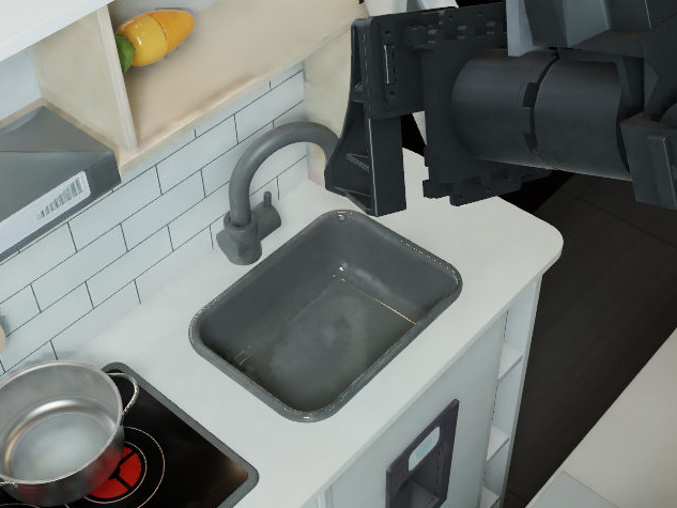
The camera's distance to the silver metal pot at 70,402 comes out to 89.3 centimeters.
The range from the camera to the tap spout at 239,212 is 97.1 centimeters.
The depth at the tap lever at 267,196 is 99.9 centimeters.
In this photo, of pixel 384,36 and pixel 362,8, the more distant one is pixel 362,8.
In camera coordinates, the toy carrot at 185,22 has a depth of 81.2 centimeters.
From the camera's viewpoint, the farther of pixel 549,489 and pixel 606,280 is pixel 606,280.
